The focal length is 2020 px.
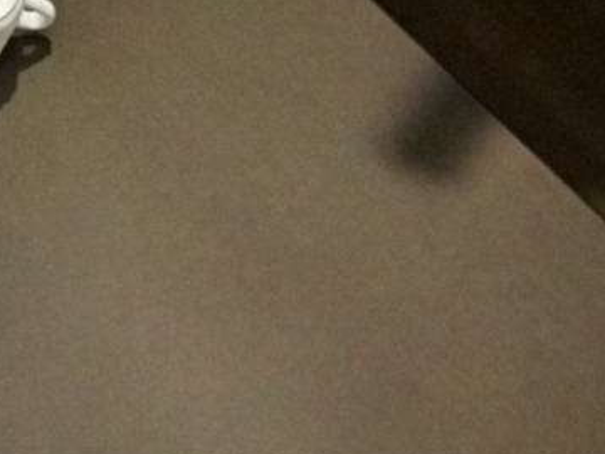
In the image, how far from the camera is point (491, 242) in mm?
1388

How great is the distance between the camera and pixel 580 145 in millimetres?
2703

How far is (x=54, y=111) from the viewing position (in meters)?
1.411

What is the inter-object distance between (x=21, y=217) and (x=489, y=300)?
1.043 feet

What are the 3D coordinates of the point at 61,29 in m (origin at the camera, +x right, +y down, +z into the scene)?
(-0.174, -0.142, 1.460)

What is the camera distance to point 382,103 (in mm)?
1456

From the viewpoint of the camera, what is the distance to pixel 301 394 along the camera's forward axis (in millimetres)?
1290

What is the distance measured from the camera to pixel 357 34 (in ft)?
4.906

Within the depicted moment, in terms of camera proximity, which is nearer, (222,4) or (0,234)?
(0,234)

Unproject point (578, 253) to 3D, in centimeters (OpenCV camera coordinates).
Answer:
(19.1, 1.8, 139.2)

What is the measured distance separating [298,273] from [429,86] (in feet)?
0.669

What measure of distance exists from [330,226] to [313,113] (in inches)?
4.02

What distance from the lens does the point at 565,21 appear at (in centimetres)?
284.9

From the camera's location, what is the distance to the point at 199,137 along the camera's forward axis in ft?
4.638

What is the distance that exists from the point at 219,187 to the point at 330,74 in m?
0.138

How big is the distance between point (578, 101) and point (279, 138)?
139.3 centimetres

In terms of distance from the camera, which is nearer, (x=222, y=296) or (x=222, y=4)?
(x=222, y=296)

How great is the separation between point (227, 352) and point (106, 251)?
11.1cm

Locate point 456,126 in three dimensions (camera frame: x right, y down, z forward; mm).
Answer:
(111, -72, 1450)

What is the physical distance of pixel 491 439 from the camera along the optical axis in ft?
4.221
